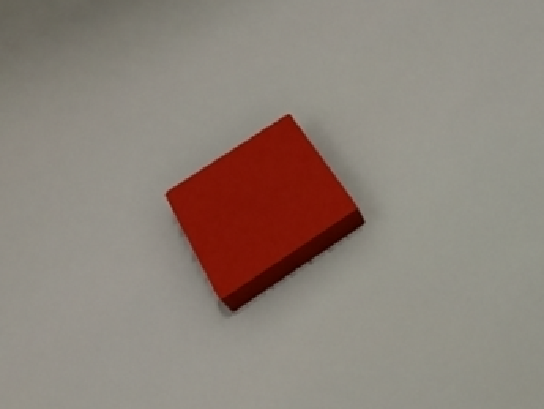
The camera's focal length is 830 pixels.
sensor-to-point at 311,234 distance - 135mm
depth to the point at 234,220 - 142mm
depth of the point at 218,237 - 142mm
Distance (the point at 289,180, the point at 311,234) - 12mm
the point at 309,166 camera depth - 143mm
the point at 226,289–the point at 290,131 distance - 31mm
